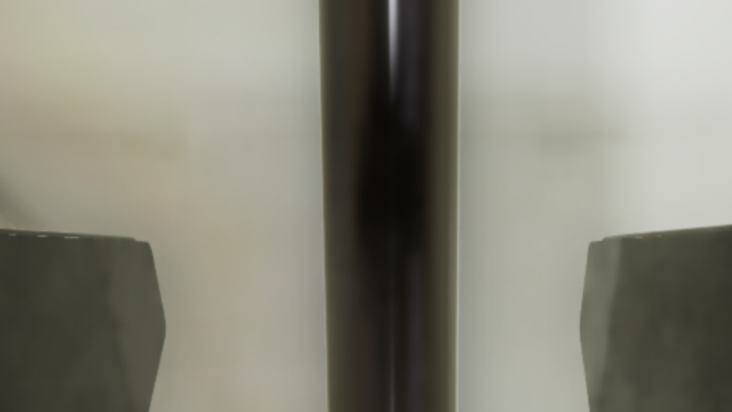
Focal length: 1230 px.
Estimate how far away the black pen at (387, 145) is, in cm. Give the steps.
Actual size ≈ 1.5 cm
Opposite edges: (320, 145), (459, 145)
Size in the image = 459 - 320 = 139 px
Distance = focal length * actual size / size in the image = 1230 * 1.5 / 139 = 13.3 cm
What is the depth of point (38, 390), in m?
0.08
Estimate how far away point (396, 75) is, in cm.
12.3
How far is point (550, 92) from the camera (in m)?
0.14
